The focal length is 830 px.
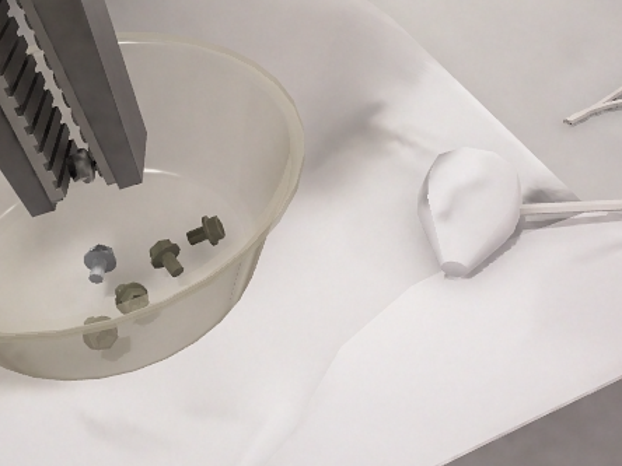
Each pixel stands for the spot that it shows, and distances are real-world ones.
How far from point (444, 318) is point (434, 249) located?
0.057ft

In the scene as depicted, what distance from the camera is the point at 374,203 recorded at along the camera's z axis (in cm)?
20.5

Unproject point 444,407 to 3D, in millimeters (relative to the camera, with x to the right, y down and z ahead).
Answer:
(24, 31, 150)

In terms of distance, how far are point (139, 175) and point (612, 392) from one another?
0.14 meters

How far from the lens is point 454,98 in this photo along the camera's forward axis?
23.0cm

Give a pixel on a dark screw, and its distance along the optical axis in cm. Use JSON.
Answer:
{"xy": [163, 252], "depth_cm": 19.0}

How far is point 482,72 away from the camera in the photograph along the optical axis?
0.33 m

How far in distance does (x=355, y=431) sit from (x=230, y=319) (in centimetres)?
4.5

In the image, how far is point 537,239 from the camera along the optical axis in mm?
189

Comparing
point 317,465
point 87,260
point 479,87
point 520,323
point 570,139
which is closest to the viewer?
point 317,465

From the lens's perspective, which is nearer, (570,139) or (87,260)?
(87,260)

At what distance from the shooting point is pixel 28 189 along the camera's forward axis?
0.532 feet

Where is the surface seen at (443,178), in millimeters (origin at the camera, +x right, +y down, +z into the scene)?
(29, -12, 185)

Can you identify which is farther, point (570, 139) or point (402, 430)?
point (570, 139)

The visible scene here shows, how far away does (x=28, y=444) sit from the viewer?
0.545ft

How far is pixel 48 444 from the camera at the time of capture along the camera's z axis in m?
0.17

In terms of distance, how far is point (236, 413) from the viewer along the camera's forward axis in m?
0.17

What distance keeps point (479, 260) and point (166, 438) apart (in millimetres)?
76
